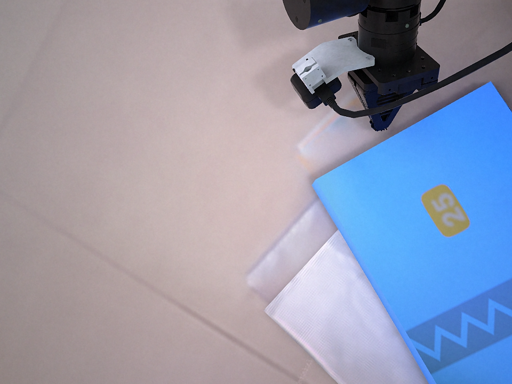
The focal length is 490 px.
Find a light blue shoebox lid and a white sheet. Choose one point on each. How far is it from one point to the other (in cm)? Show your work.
Light blue shoebox lid: at (474, 200), depth: about 53.4 cm
White sheet: at (362, 342), depth: about 57.4 cm
Difference across the image: about 20.3 cm
Depth difference = 57.4 - 53.4 = 4.0 cm
Total distance = sqrt(difference across the image^2 + depth difference^2) = sqrt(20.3^2 + 4.0^2) = 20.7 cm
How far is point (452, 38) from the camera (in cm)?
57.7
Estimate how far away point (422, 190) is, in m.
0.545
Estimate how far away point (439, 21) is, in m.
0.581
